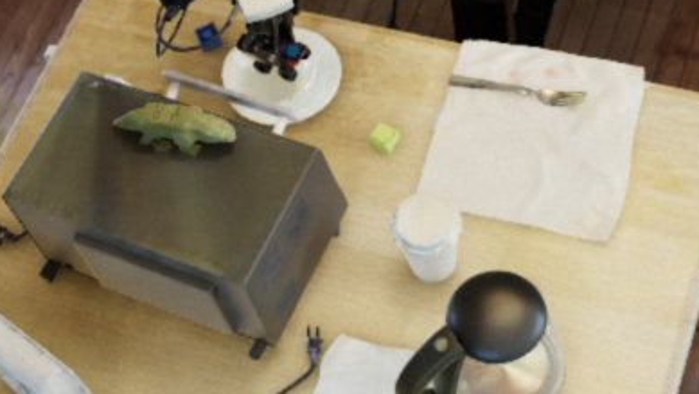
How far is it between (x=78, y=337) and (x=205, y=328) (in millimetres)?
177

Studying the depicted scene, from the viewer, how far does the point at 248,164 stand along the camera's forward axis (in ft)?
5.456

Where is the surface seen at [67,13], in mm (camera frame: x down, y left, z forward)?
(-451, 695, 3325)

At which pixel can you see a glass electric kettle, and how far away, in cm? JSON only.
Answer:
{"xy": [509, 321], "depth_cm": 148.5}

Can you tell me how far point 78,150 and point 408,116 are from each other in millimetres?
478

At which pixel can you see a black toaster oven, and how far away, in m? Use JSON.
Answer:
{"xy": [216, 209], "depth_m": 1.637}

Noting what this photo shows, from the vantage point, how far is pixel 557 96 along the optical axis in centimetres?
188.6

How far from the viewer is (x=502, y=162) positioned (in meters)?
1.846

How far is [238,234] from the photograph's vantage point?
5.295ft

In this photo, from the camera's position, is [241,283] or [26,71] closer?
[241,283]

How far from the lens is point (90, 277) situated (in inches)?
71.94

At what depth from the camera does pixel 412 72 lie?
6.398 ft

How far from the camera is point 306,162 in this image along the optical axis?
65.04 inches

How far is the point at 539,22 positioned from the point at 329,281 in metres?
1.315

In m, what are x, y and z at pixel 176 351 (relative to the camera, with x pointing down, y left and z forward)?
(0.206, 0.229, 1.776)

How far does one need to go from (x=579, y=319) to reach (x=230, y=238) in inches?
18.23

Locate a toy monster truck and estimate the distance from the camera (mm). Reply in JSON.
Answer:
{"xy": [286, 71], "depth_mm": 1854}

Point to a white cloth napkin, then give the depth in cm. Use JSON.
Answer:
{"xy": [522, 164], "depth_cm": 184.0}

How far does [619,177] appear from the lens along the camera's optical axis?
180.8cm

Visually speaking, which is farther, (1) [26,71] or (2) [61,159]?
(1) [26,71]

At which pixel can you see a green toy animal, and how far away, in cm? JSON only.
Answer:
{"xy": [207, 125], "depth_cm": 164.2}
